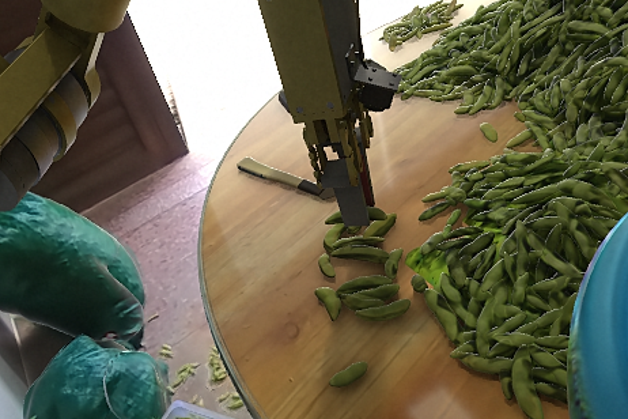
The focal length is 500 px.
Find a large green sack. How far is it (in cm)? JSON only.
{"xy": [37, 279], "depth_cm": 141.9}
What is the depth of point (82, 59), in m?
0.420
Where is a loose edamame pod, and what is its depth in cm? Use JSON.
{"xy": [398, 310], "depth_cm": 41.3}
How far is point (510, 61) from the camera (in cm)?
63.1
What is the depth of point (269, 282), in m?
0.496
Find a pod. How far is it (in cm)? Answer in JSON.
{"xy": [560, 374], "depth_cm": 32.8}
